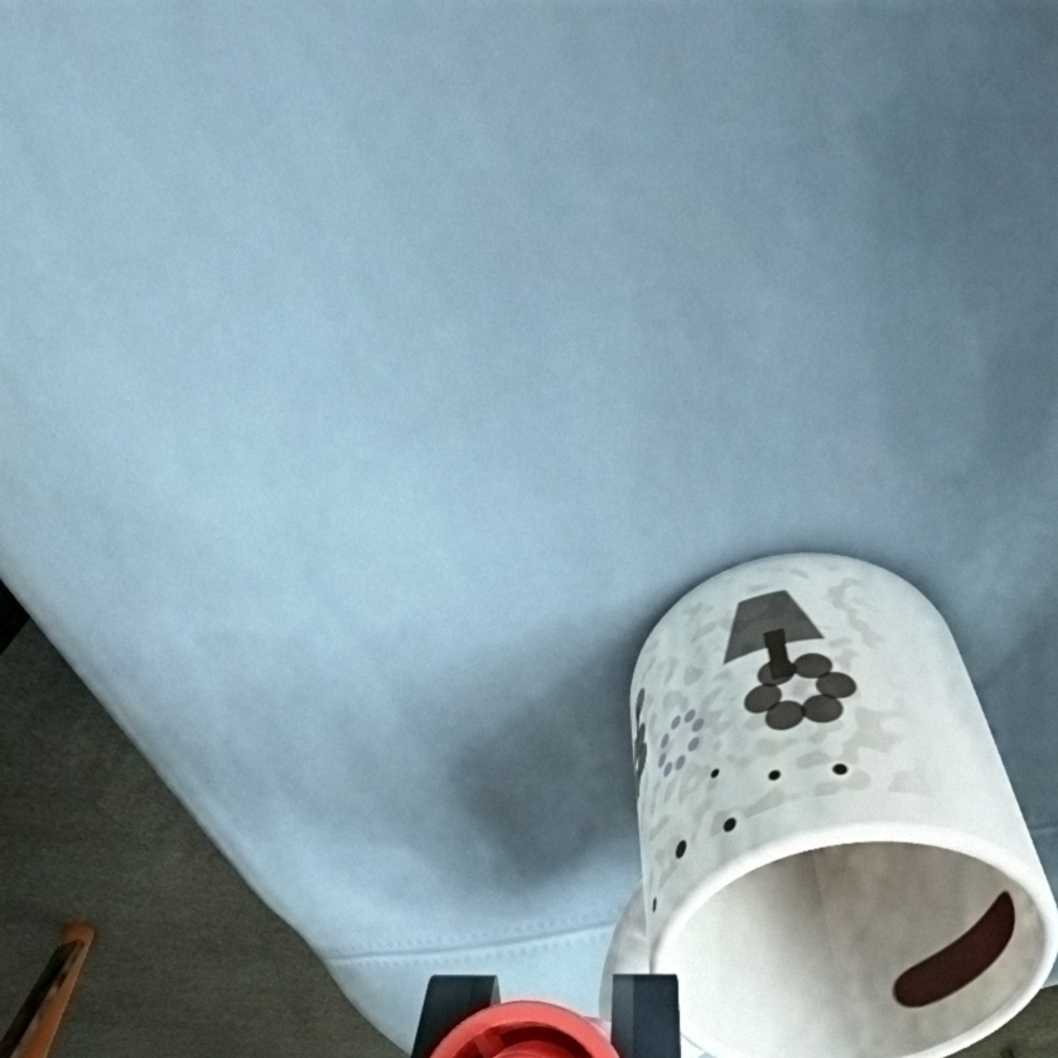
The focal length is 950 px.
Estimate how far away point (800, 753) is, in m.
0.199
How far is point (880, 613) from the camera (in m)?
0.239
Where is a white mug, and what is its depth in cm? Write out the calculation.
Position in the image: (841, 692)
Edge pixels: (637, 798), (1031, 839)
Size in pixels = √((1031 - 637)² + (839 - 798)²) = 396 px
Real size ≈ 8.9 cm
Distance = focal length × real size / size in pixels = 950 × 8.9 / 396 = 21.4 cm
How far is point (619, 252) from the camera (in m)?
0.210
